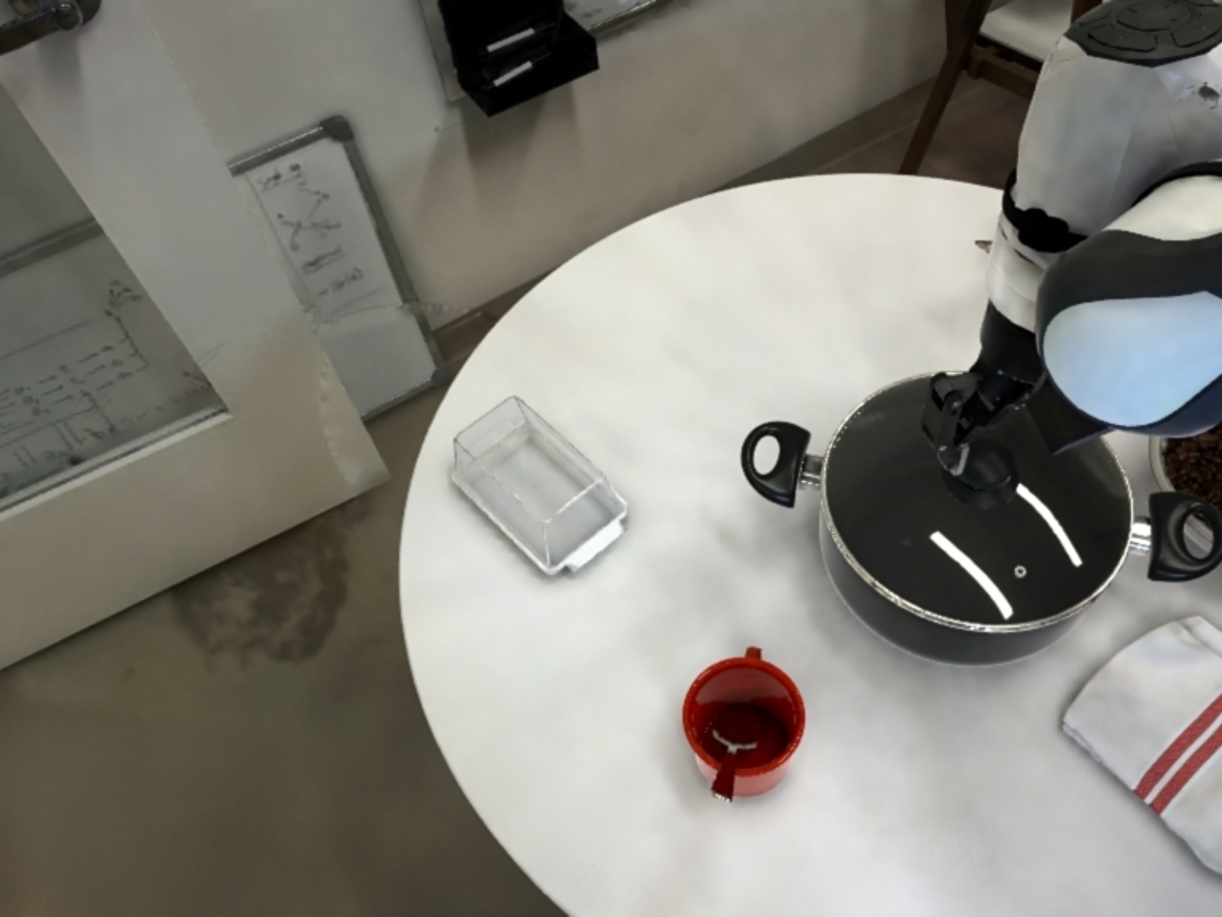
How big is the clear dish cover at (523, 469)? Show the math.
True size ≈ 15.2 cm
Edges: (476, 421), (591, 537)
Size in the image = √((591 − 476)² + (537 − 421)²) = 163 px
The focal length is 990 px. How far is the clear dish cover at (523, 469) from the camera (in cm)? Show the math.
Depth = focal length × true size ÷ size in the image = 990 × 15.2 ÷ 163 = 92.3 cm
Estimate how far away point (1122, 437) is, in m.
0.956
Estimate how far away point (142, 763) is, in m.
1.587
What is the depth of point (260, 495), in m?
1.718
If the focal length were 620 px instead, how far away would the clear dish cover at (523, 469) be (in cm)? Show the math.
Depth = focal length × true size ÷ size in the image = 620 × 15.2 ÷ 163 = 57.8 cm
